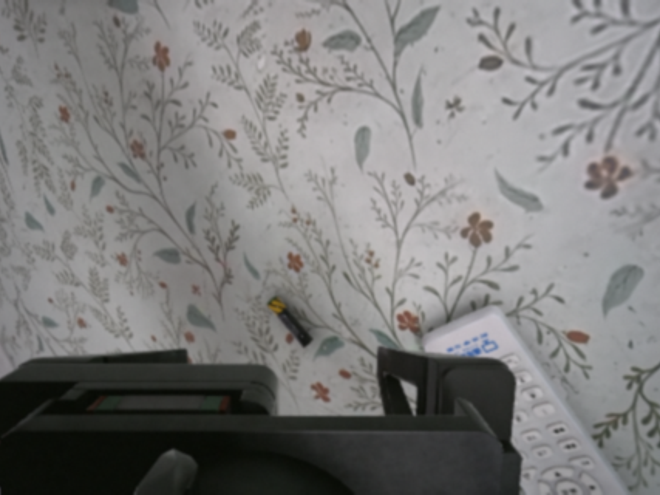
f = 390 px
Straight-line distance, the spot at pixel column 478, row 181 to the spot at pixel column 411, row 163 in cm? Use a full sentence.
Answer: Measured in 3D, the distance from the spot at pixel column 478, row 181 to the spot at pixel column 411, row 163 is 3.8 cm.
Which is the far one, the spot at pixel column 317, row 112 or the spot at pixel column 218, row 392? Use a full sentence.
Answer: Given the spot at pixel column 317, row 112 and the spot at pixel column 218, row 392, the farther one from the lens is the spot at pixel column 317, row 112.
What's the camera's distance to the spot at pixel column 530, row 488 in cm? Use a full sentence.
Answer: Along the camera's viewing axis, the spot at pixel column 530, row 488 is 23.5 cm out.
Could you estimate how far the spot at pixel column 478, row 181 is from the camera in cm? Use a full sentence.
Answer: The image puts the spot at pixel column 478, row 181 at a depth of 22.0 cm.
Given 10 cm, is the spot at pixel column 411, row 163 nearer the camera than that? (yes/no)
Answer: No.
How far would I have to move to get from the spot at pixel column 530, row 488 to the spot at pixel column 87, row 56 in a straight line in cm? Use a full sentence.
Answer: distance from the spot at pixel column 530, row 488 to the spot at pixel column 87, row 56 is roughly 43.9 cm
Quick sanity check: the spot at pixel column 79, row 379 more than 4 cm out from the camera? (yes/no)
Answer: Yes.
